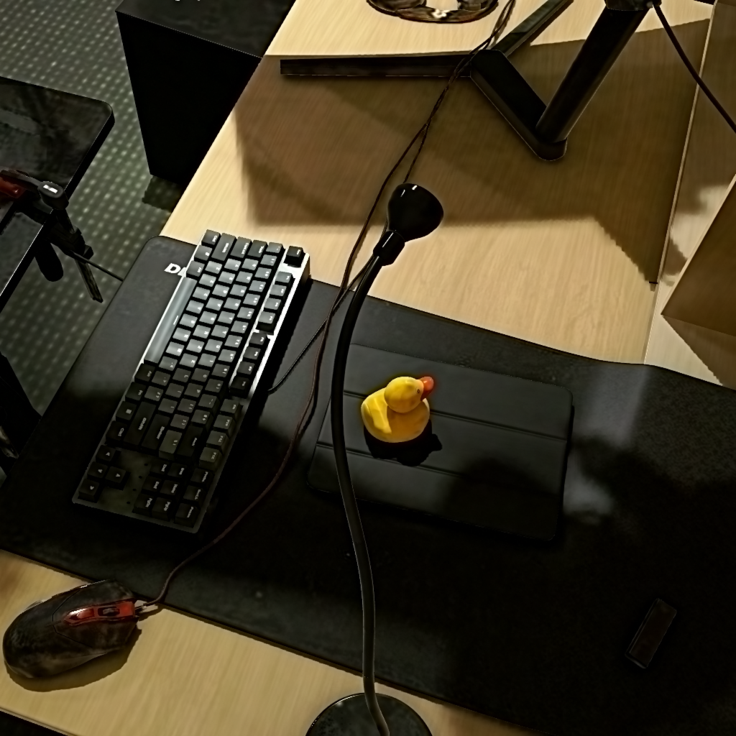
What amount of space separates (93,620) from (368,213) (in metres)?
0.572

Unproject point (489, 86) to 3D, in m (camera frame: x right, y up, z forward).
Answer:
(0.162, 0.375, 1.225)

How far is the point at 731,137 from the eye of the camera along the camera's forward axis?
1.204m

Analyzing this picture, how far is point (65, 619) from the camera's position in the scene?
2.661 feet

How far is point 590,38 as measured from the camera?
100.9cm

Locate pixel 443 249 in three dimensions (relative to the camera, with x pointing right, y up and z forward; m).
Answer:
(0.090, 0.143, 1.105)

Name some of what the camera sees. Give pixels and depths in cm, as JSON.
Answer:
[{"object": "black monitor", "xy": [573, 94], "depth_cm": 107.6}, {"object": "black gooseneck microphone", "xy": [420, 208], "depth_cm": 51.4}, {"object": "yellow duck", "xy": [379, 411], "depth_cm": 93.3}]

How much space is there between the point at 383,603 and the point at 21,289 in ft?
4.547

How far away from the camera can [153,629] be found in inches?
33.47

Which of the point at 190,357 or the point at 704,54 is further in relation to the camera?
the point at 704,54

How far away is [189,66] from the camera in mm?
1799

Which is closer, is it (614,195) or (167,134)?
(614,195)

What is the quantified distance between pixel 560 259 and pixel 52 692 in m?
0.722

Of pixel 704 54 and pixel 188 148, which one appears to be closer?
pixel 704 54

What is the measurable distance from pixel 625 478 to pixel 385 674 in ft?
1.019

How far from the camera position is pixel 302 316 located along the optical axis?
1.038 metres

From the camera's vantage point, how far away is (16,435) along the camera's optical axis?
58.16 inches

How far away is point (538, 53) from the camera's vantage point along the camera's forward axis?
1301mm
